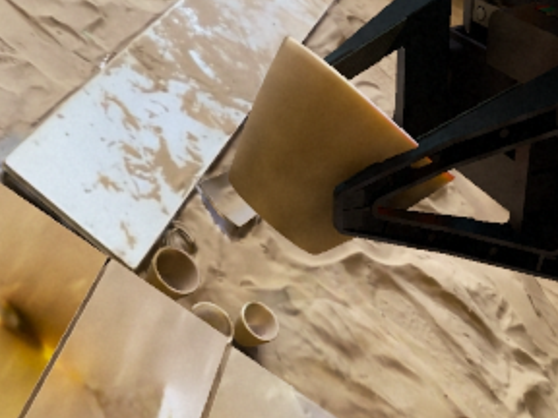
How far away from the viewer does the long flat board at [113, 171] sit?
110.3 centimeters
The surface at [88, 190] and the clay cup at [310, 119]: which of them is farther from the lens?
the surface at [88, 190]
How far is the long flat board at [113, 171] from the surface at [35, 163]?
11.3 centimeters
For this image, is the camera closer to the surface at [417, 235] or not, when compared with the surface at [59, 281]?
yes
Work out how far the surface at [35, 163] is from the camera's viewpoint.
102.3 centimeters
Estimate how far the surface at [88, 190] lies from the clay cup at [310, 119] in the physical scene.
83.2 centimeters
Is the surface at [305, 169] nearer than 60 centimeters to the camera or not?
yes
